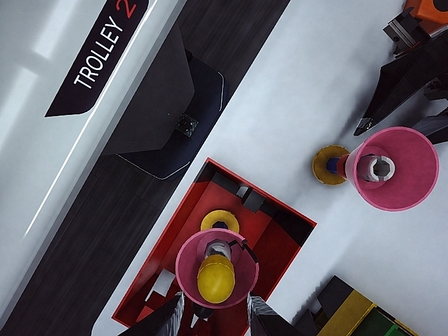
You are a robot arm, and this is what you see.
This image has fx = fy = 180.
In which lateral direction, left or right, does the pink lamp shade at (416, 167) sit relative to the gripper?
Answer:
Right
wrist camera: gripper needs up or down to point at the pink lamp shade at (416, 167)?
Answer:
Up
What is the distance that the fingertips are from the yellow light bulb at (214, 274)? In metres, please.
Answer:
Around 0.013 meters
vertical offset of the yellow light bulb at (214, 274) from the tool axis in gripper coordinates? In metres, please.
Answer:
Up: 0.011 meters
